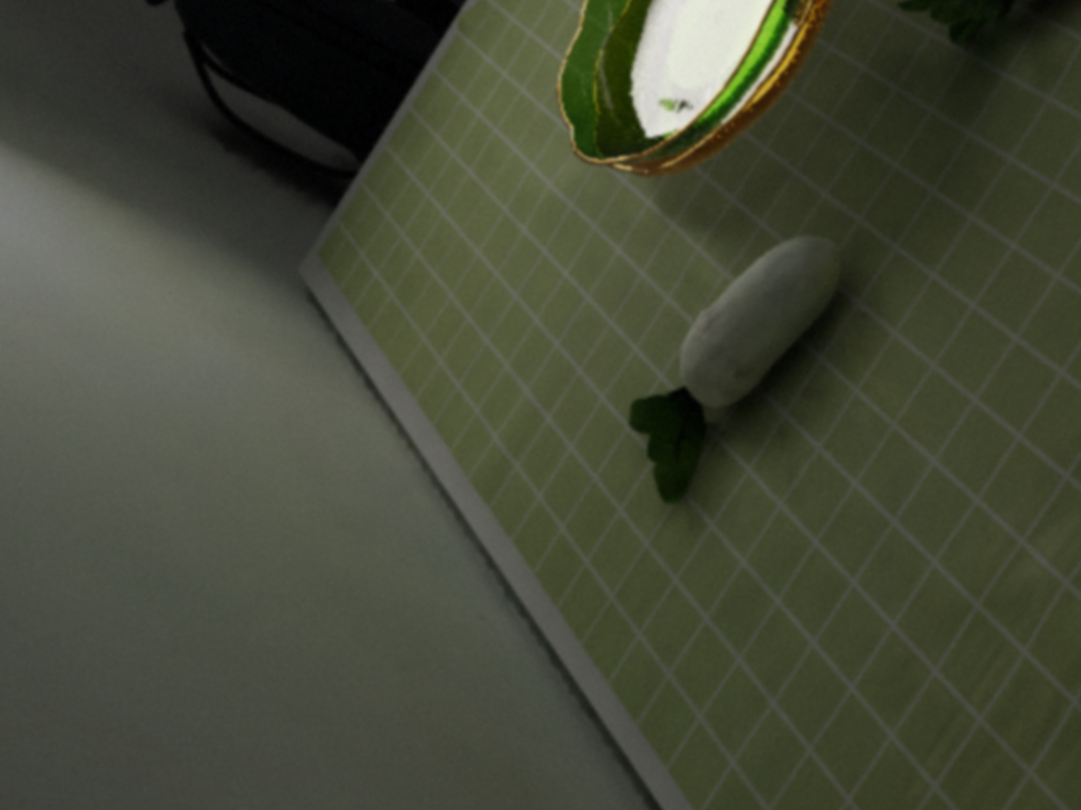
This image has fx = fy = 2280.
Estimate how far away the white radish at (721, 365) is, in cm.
140.1
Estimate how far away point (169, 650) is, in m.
1.094
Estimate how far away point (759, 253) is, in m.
1.440
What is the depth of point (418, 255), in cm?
183.9
